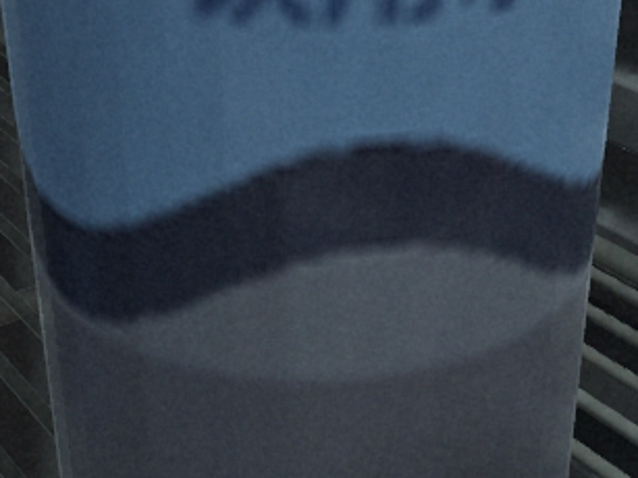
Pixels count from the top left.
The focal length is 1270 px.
> How far apart, point to point, are the point at <464, 362> and the point at <63, 119> (centimetres)?
3.9 cm.
> depth of the point at <485, 192>
Answer in centimetres.
10.0 cm.
> What's the camera's distance to the point at <63, 119> (centimetres)?
10.2 cm.
> Distance of the point at <599, 410> from the lens (centimetres)?
19.6 cm.
> Estimate the distance from the camera to the point at <464, 362>. Answer in centimetres.
10.7 cm.
> Work out how far the point at <553, 244> is from the camera's viewpoint. Answer in centimetres.
10.9 cm.
